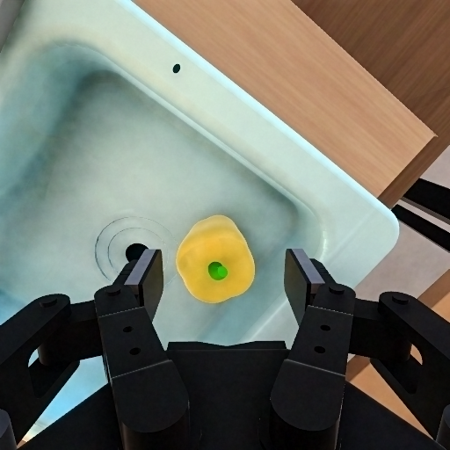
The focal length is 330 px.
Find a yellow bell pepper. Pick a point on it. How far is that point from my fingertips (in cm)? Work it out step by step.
Where the fingertips would meet: pixel (224, 269), depth ≈ 15.4 cm
Yellow bell pepper: pixel (225, 257), depth ≈ 17.8 cm
Forward = object depth - fingertip depth = 17.8 - 15.4 = 2.4 cm
Right of the fingertips ≈ 0.1 cm
Down from the fingertips ≈ -0.3 cm
Distance = sqrt(forward^2 + right^2 + down^2) = sqrt(2.4^2 + 0.1^2 + (-0.3)^2) = 2.4 cm
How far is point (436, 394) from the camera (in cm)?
8.4
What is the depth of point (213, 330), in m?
0.244
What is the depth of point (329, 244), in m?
0.176
